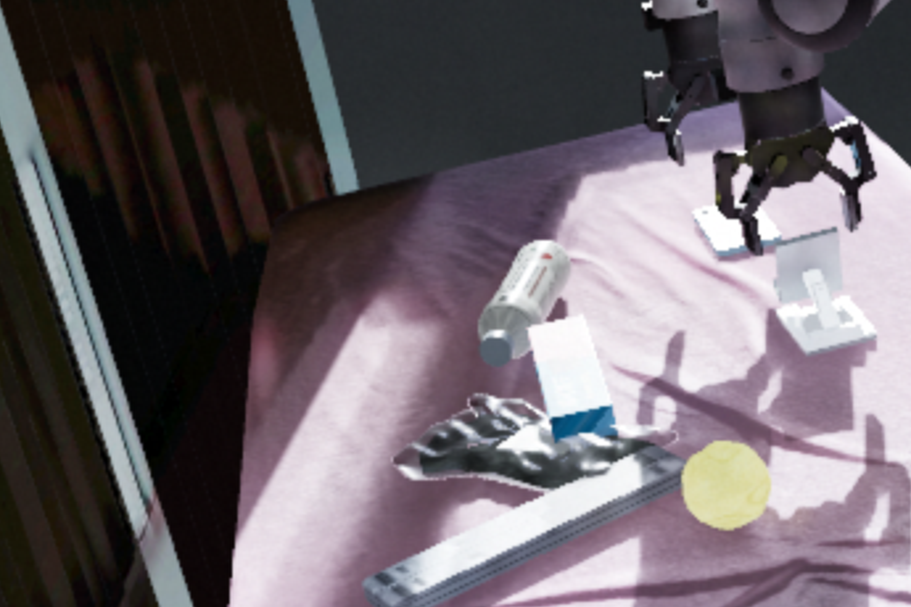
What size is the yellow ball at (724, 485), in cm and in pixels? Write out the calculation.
Physical size ≈ 6.8 cm
Opposite edges: (689, 510), (762, 461)
Size in the image = sqrt((762 - 689)^2 + (510 - 461)^2) = 88 px
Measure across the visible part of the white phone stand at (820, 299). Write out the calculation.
Physical size ≈ 11.4 cm
Opposite edges: (804, 234), (833, 350)
Size in the image = sqrt((833 - 804)^2 + (350 - 234)^2) = 120 px
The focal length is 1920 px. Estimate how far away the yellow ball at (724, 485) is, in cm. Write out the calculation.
Depth = focal length * physical size / size in the image = 1920 * 6.8 / 88 = 148.4 cm
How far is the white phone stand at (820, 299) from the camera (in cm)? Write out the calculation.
Depth = focal length * physical size / size in the image = 1920 * 11.4 / 120 = 182.4 cm
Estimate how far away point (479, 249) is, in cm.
224.3
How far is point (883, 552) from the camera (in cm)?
142.7
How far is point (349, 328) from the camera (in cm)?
210.2
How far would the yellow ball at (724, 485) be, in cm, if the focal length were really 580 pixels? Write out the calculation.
Depth = focal length * physical size / size in the image = 580 * 6.8 / 88 = 44.8 cm
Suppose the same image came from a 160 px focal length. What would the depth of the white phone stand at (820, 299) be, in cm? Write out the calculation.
Depth = focal length * physical size / size in the image = 160 * 11.4 / 120 = 15.2 cm
